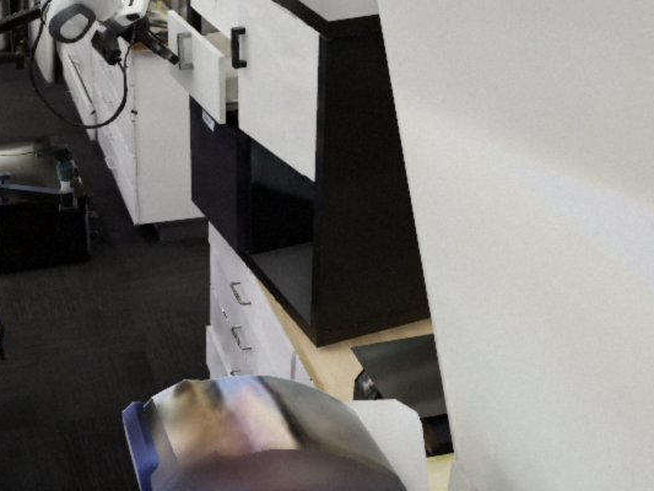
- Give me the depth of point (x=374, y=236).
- 262 centimetres.
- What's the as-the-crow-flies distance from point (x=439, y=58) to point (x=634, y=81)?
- 52 centimetres.
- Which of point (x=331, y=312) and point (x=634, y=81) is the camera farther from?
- Point (x=331, y=312).
